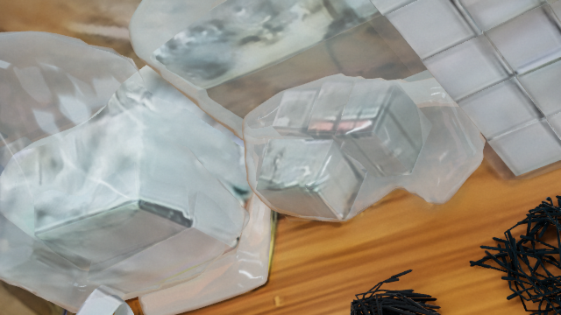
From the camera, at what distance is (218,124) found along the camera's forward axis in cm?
82.0

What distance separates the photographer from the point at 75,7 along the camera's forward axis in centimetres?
96.9

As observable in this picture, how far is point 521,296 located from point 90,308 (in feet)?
1.119

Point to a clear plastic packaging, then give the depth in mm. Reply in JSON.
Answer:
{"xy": [410, 141], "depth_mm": 709}

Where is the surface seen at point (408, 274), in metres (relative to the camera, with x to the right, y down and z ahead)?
(0.085, 0.078, 0.703)

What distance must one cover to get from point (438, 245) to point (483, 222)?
3.4cm

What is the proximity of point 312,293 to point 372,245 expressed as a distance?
54 mm

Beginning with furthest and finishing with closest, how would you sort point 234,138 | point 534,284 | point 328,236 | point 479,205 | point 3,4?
1. point 3,4
2. point 234,138
3. point 328,236
4. point 479,205
5. point 534,284

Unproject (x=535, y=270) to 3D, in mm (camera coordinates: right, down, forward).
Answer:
(154, 69, 639)

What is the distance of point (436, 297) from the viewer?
0.678m

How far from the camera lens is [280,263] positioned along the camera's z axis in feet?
2.562

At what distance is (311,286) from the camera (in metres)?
0.749

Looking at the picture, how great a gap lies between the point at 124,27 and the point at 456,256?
0.435 meters

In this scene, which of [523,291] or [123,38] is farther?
[123,38]

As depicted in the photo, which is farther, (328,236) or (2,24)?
(2,24)

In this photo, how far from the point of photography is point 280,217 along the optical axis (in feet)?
2.659

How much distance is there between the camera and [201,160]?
789 millimetres

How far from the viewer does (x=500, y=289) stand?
2.141 feet
